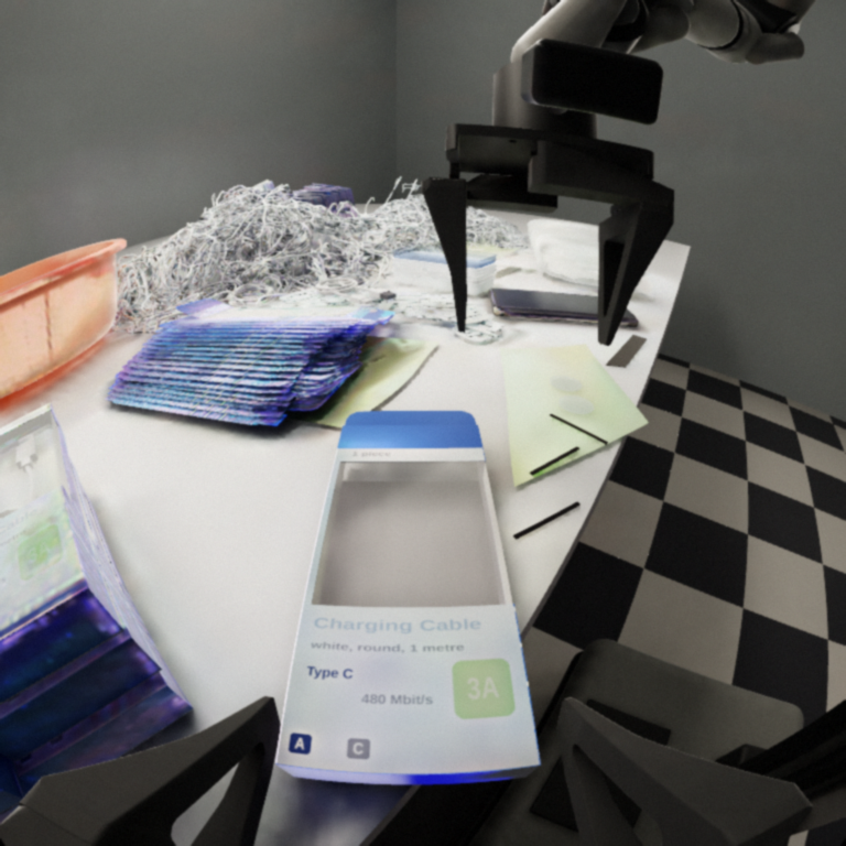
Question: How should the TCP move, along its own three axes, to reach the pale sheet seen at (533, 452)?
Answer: Relative to the gripper's fingertips, the pale sheet seen at (533, 452) is positioned 2.5 in to the right, 2.2 in up and 5.4 in forward.

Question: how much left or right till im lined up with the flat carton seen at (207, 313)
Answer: Seen from the wrist camera, the flat carton seen at (207, 313) is offset from the fingertips by 8.1 in to the left.

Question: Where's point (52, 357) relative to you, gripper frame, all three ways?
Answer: To touch point (52, 357), the robot must shift its gripper 14.3 in to the left, 5.1 in up and 8.5 in forward.

